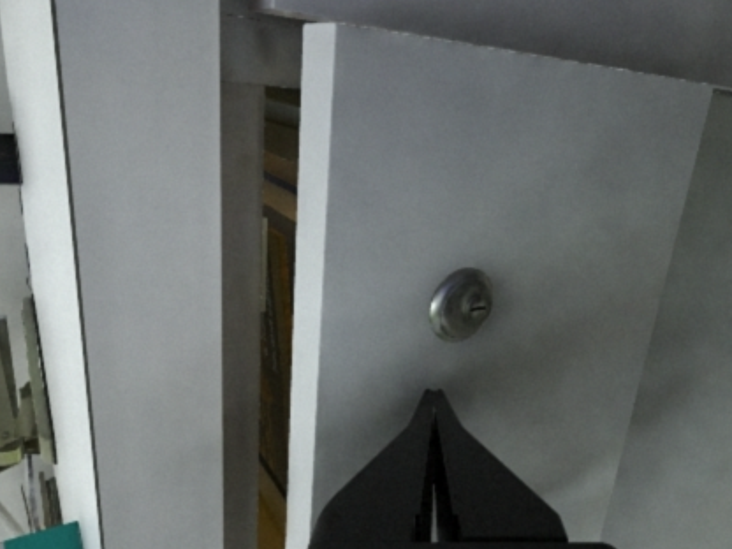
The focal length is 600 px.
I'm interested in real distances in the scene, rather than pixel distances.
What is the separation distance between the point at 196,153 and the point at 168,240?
0.026 m

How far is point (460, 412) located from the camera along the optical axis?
7.92 inches

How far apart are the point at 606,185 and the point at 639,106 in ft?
0.094

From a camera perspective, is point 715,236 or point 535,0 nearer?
point 535,0

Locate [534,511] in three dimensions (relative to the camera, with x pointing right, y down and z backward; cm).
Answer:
(3.5, 4.9, -11.8)

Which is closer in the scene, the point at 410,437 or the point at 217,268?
the point at 410,437

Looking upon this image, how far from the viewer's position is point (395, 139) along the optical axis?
15.6cm

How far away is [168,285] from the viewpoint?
0.181m

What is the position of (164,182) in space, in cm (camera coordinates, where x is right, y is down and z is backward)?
(-5.5, -2.5, -17.2)

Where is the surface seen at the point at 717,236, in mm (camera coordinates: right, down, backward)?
(199, -22, -320)

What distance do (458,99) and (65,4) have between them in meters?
0.096

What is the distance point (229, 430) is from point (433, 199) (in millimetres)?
124

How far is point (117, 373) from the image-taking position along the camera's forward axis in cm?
18.2

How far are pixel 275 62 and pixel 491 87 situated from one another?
0.072 meters

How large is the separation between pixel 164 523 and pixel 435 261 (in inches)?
5.00

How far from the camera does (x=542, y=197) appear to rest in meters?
0.189

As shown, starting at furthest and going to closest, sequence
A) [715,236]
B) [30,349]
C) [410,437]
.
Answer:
[30,349], [715,236], [410,437]

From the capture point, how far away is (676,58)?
0.842 feet

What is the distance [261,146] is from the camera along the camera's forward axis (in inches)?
7.99

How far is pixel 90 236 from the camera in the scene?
0.549ft

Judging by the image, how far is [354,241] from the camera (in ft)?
0.525

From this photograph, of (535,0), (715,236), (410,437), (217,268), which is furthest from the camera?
(715,236)

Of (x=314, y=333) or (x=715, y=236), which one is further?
(x=715, y=236)
